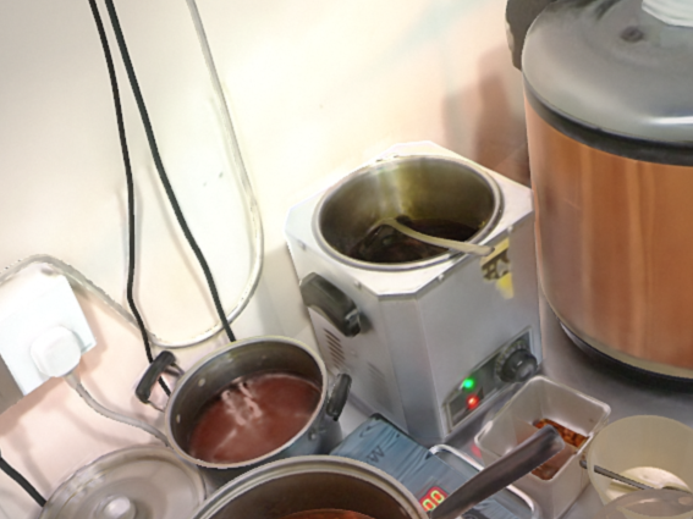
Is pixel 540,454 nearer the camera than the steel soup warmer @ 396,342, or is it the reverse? The closer one is pixel 540,454.
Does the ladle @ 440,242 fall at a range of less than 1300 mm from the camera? Yes
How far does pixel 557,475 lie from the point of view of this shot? 818 mm, roughly.
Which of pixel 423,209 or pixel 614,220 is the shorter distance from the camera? It looks like pixel 614,220 is nearer.
